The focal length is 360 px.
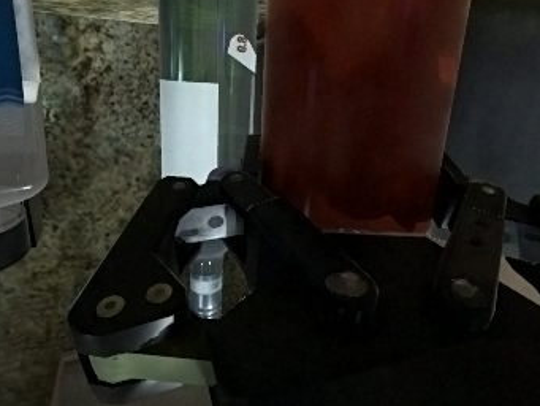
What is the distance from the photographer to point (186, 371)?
0.079 meters

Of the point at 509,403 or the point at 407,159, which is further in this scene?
the point at 407,159

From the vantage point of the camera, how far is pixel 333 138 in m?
0.110

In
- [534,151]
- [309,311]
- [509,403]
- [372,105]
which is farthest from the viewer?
[534,151]

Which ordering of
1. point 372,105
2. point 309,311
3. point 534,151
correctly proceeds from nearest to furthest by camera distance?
1. point 309,311
2. point 372,105
3. point 534,151

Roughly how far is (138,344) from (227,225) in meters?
0.052

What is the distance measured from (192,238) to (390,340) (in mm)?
71

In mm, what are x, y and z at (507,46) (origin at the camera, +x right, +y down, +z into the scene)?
(117, -78, 167)

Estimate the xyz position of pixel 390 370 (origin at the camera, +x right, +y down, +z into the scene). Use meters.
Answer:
(0.015, 0.020, 0.046)

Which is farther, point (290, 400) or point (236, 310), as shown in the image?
point (236, 310)

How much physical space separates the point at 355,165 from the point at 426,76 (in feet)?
0.112

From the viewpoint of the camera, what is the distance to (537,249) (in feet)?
0.384

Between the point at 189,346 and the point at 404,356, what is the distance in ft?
0.142

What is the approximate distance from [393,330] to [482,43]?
6.50 inches

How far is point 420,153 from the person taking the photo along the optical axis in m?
0.114

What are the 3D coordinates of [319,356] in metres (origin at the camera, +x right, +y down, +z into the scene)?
(0.009, 0.028, 0.070)

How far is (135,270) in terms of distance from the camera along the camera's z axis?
0.277 ft

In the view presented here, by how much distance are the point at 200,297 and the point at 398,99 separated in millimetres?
278

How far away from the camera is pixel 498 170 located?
19.3cm

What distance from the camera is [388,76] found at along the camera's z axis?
0.102 metres

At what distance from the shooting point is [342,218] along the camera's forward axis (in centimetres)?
11.9

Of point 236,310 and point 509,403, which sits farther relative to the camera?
point 236,310

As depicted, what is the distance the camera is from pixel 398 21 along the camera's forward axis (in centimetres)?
9.6
